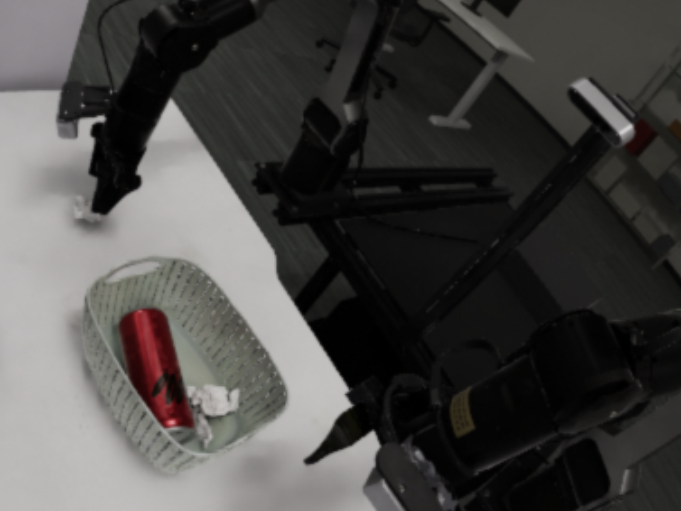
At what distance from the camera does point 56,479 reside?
0.43 meters

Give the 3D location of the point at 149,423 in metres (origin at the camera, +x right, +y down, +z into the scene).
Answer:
(-0.164, 0.148, 0.442)

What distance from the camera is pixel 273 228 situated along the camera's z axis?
206.3 cm

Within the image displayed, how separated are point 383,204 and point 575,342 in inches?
29.31

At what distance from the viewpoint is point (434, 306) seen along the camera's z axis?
79.5 cm

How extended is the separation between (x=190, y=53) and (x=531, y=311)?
34.37 inches

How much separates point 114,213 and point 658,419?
71.7 centimetres

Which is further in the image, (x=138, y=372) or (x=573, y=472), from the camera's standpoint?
(x=573, y=472)

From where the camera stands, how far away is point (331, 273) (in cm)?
113.4

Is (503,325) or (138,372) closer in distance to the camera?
(138,372)

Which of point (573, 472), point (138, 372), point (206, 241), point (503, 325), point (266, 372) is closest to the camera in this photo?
point (138, 372)

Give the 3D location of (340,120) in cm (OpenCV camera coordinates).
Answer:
(0.3, -19.5, 77.7)

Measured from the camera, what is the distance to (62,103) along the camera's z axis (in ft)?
1.69

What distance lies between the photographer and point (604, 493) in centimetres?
55.4

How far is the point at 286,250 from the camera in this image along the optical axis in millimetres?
2018

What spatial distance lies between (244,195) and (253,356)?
159.9 cm

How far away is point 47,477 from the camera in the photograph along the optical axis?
1.407 feet
